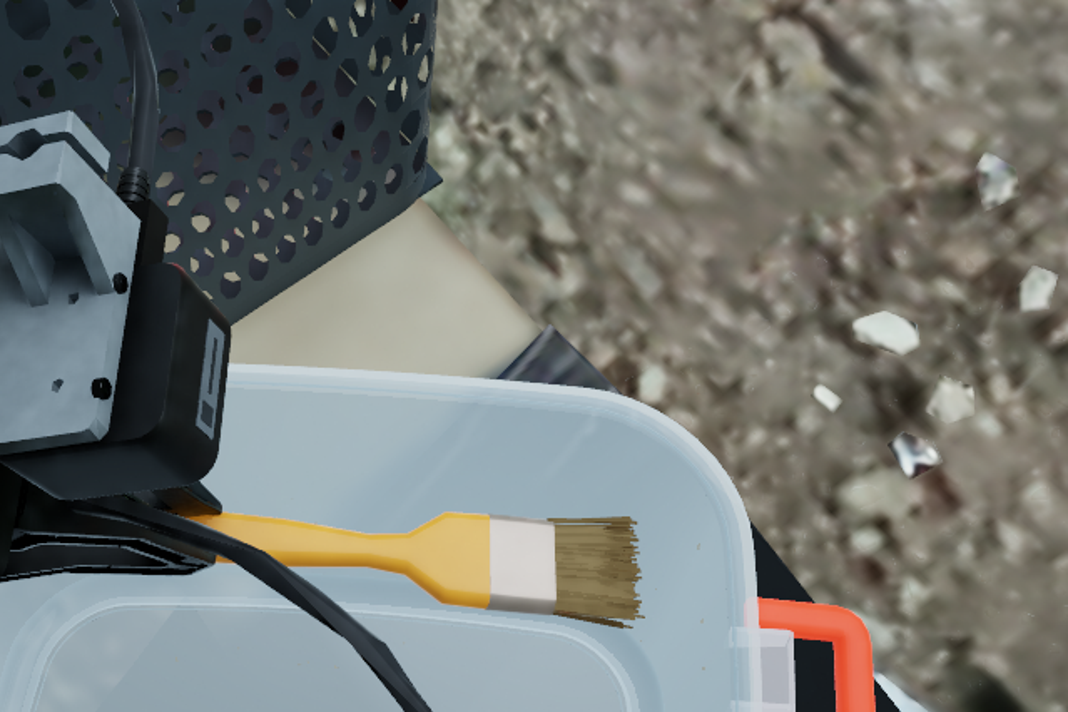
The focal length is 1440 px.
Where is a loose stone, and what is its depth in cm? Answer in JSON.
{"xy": [905, 331], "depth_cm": 152.4}
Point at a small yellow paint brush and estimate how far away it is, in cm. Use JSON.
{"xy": [579, 579], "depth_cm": 41.7}
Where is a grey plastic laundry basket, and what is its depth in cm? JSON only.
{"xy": [258, 52], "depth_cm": 57.6}
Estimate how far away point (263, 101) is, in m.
0.603
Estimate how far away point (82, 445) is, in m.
0.283
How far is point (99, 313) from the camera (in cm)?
28.8
